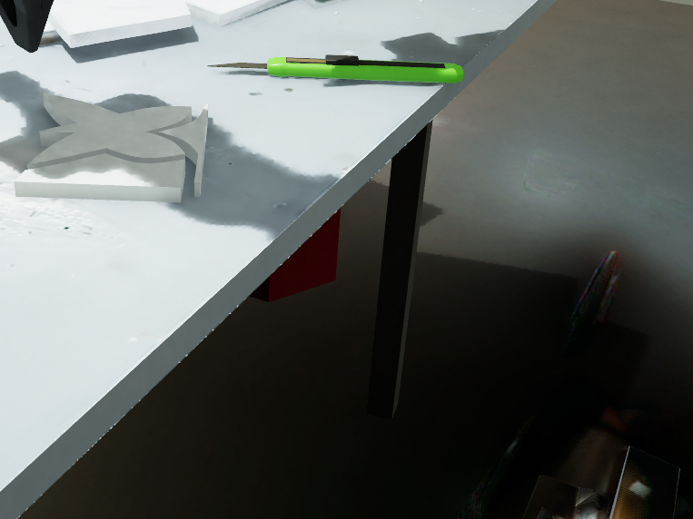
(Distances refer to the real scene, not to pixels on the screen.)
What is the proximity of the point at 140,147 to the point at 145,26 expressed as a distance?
0.157 m

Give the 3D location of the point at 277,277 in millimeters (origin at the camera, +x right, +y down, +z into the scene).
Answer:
(-87, 22, 1298)

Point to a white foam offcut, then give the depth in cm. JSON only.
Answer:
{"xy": [187, 134], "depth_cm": 57.8}

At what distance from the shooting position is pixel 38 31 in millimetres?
541

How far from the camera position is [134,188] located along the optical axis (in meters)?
0.528

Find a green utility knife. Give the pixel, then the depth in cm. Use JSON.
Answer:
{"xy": [341, 67], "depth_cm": 67.1}

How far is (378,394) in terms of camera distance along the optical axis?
1129 mm

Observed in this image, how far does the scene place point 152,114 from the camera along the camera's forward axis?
1.953ft

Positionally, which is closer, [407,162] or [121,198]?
[121,198]

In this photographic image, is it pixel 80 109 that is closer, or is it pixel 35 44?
pixel 35 44

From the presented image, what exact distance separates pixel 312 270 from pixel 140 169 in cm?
79.2

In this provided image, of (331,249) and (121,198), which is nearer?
(121,198)

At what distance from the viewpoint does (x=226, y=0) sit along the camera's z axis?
75.6cm

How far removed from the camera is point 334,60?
67.0 cm

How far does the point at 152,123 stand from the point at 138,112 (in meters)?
0.016

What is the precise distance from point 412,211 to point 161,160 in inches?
18.40

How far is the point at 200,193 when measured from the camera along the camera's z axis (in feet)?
1.779

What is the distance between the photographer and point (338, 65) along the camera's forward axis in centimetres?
67.1

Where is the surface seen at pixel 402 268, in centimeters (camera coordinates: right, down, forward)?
(5.7, 0.9, 103.1)
